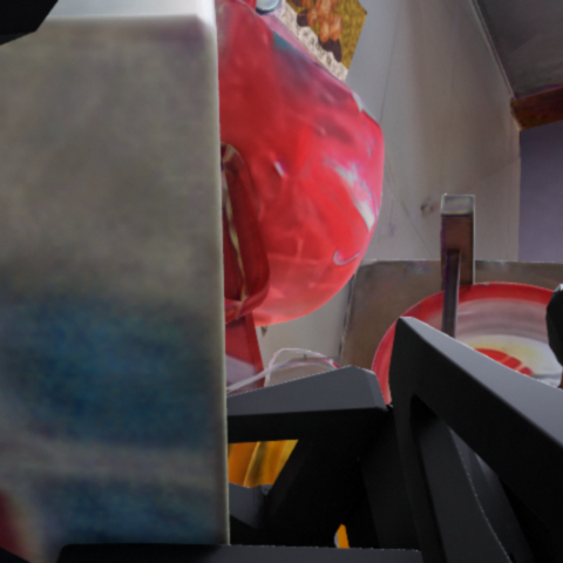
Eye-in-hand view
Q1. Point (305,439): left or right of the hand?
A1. That's right.

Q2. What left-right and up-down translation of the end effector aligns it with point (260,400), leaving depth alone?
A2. You'd go 2.3 cm to the right and 4.9 cm down.

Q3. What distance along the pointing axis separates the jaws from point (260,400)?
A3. Approximately 4.3 cm.

